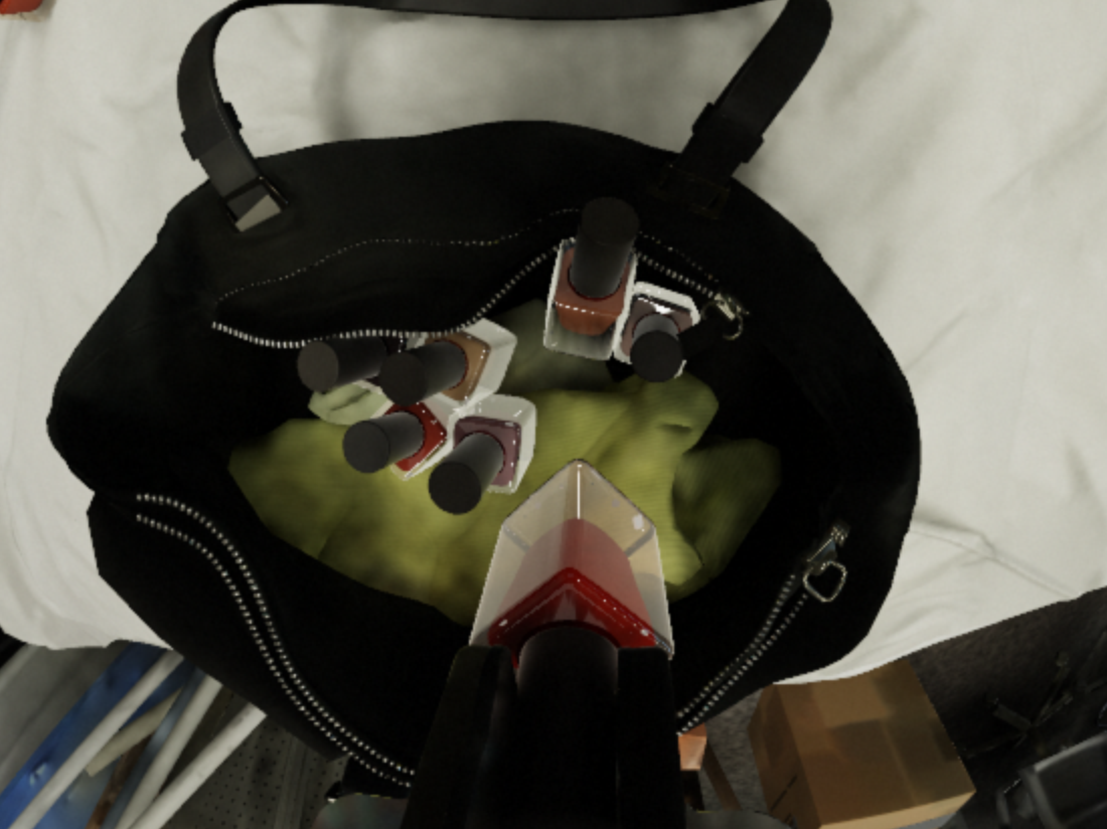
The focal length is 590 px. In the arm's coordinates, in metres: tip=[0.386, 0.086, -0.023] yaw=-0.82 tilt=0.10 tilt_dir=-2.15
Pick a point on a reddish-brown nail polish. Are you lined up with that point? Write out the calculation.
Reddish-brown nail polish: pixel (566, 308)
Spot straight below the gripper: (567, 659)
Gap right in the picture ≈ -0.004 m
Gap up in the picture ≈ 0.021 m
Picture right, in the arm's axes = (cos(yaw), sin(yaw)) = (cos(-0.82), sin(-0.82)) = (0.682, -0.731)
Picture up, in the arm's axes = (-sin(yaw), cos(yaw)) = (0.731, 0.682)
Move = gap right × picture right + gap up × picture up = -0.004 × (0.682, -0.731) + 0.021 × (0.731, 0.682) = (0.013, 0.017) m
Goal = tip + move = (0.386, 0.086) + (0.013, 0.017) = (0.399, 0.103) m
Distance to move = √(0.013² + 0.017²) = 0.021 m
Lined up (within 0.02 m)? 0.021 ≥ 0.02, so no
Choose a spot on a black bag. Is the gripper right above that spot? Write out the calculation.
Black bag: pixel (260, 596)
Spot straight below the gripper: (567, 659)
Gap right in the picture ≈ -0.096 m
Gap up in the picture ≈ -0.043 m (as if seen from straight overhead; perspective puts the point's pixel above the landing spot)
Picture right, in the arm's axes = (cos(yaw), sin(yaw)) = (cos(-0.82), sin(-0.82)) = (0.682, -0.731)
Picture up, in the arm's axes = (-sin(yaw), cos(yaw)) = (0.731, 0.682)
Move = gap right × picture right + gap up × picture up = -0.096 × (0.682, -0.731) + (-0.043) × (0.731, 0.682) = (-0.097, 0.041) m
Goal = tip + move = (0.386, 0.086) + (-0.097, 0.041) = (0.289, 0.127) m
Distance to move = √((-0.097)² + 0.041²) = 0.105 m
Lined up (within 0.02 m)? 0.105 ≥ 0.02, so no
